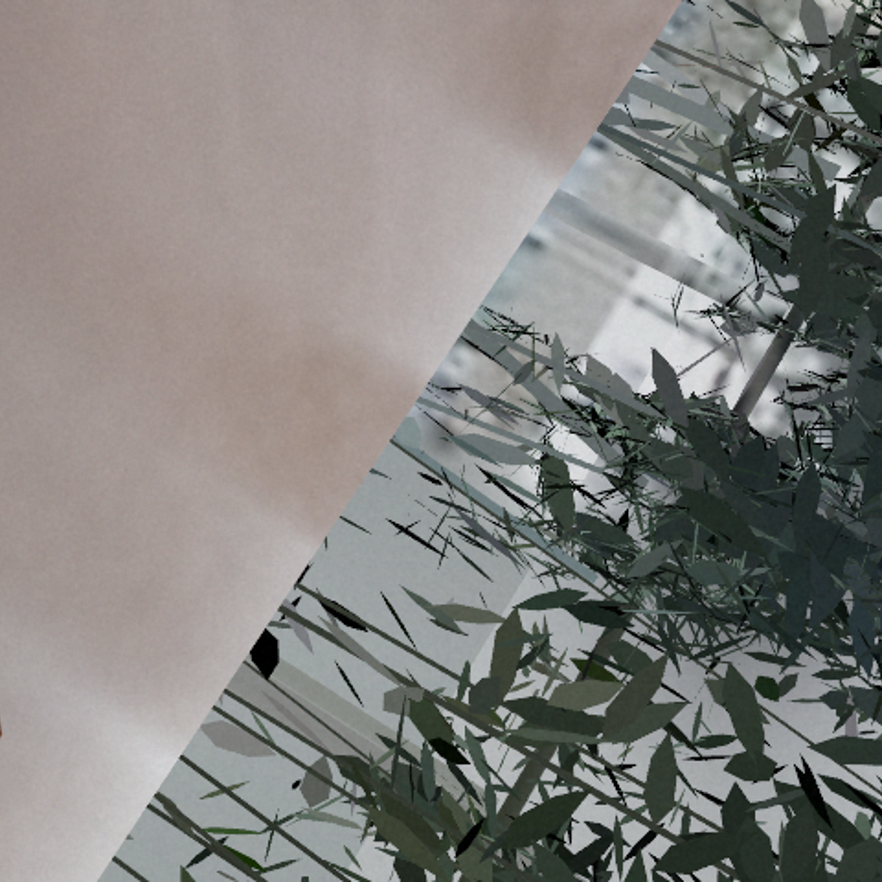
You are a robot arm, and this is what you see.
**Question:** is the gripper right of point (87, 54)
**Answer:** yes

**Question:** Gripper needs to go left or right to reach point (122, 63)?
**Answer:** left

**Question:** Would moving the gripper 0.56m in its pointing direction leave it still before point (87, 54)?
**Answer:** no

